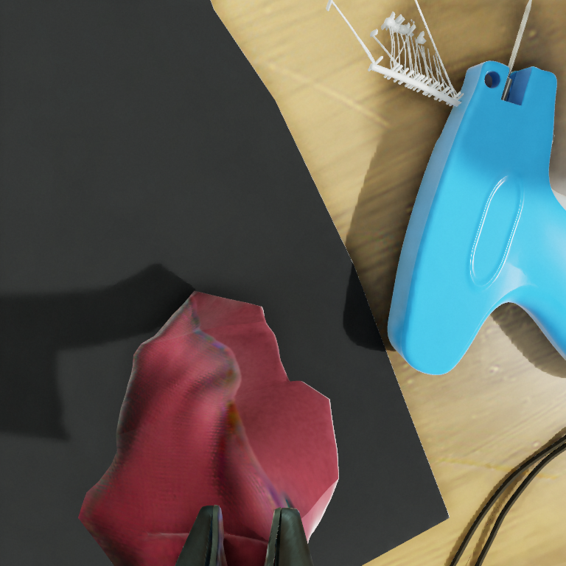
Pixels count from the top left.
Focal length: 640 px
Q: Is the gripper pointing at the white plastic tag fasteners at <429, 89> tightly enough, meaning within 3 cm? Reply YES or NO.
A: NO
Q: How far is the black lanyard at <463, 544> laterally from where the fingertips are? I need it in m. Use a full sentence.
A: The sideways correction needed to align the end effector with the black lanyard at <463, 544> is 0.080 m right.
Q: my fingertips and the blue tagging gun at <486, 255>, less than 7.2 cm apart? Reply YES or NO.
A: NO
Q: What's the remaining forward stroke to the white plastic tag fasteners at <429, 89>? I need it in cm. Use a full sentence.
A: The approach-axis offset between the TCP and the white plastic tag fasteners at <429, 89> is 14.0 cm.
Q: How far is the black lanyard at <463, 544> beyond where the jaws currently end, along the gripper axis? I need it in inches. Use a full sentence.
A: Counting only the direction the gripper points, the black lanyard at <463, 544> is ahead of the jaw tips by 3.1 in.
